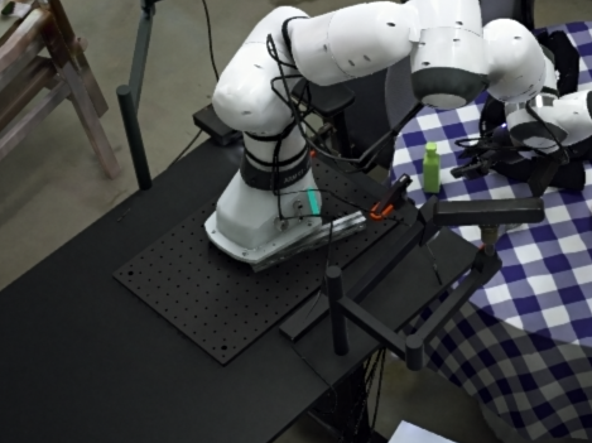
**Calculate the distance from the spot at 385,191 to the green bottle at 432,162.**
0.16 metres

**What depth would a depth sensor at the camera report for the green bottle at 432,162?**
2.87 metres

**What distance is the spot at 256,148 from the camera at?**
2.51 metres

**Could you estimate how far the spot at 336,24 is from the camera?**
2.26 metres

